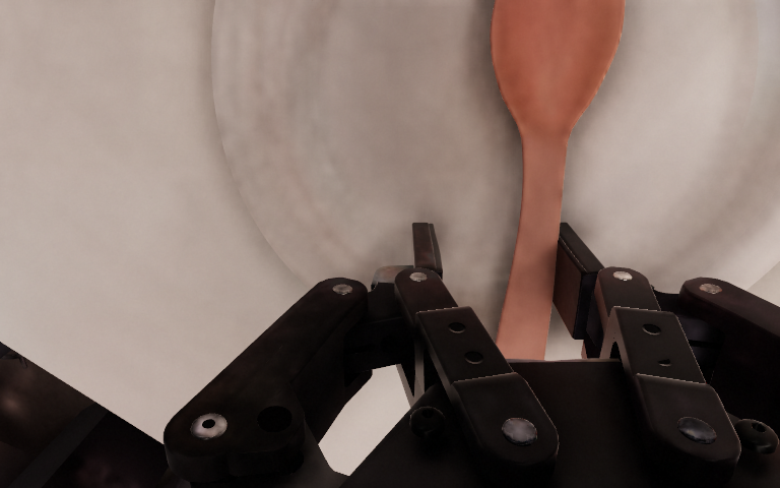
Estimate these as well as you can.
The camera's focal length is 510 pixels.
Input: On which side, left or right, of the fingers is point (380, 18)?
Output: left
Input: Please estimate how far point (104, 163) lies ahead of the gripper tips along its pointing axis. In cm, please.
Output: 2.3 centimetres
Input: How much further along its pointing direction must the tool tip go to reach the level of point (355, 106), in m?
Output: 0.009 metres
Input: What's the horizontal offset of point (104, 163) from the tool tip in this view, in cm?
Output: left 13.9 centimetres
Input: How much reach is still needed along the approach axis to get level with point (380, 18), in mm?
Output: 8 millimetres
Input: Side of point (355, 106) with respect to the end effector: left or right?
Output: left
